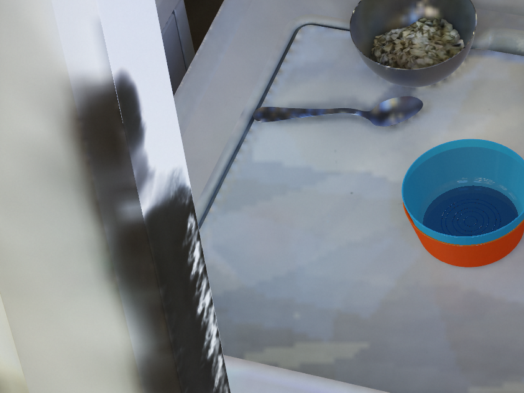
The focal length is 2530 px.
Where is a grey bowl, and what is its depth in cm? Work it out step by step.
Location: (386, 10)
Edges: (361, 57), (472, 2)
Size in pixels = √((472 − 361)² + (57 − 2)²) = 124 px
Actual size ≈ 12.5 cm
Distance = focal length × actual size ÷ size in pixels = 2530 × 12.5 ÷ 124 = 255.0 cm
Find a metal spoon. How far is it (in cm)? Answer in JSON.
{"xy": [387, 109], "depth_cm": 242.9}
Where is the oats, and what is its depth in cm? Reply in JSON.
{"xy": [446, 35], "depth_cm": 246.1}
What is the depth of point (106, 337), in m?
1.49
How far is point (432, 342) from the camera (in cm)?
224.1
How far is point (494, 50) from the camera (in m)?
2.49
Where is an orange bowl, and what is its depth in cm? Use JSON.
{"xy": [455, 252], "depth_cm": 226.6}
